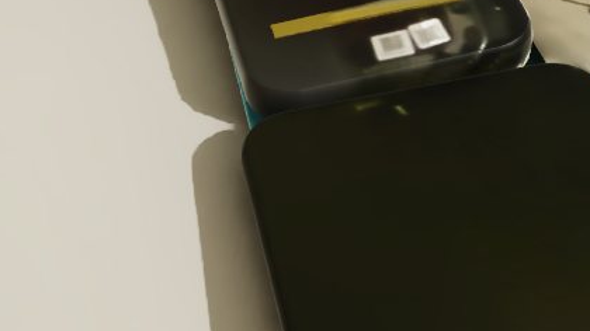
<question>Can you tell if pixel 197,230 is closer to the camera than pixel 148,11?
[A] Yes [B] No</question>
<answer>[A]</answer>
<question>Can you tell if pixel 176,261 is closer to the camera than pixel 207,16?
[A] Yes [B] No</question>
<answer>[A]</answer>
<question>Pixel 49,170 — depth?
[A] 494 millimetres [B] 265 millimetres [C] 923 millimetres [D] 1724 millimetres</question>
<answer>[B]</answer>
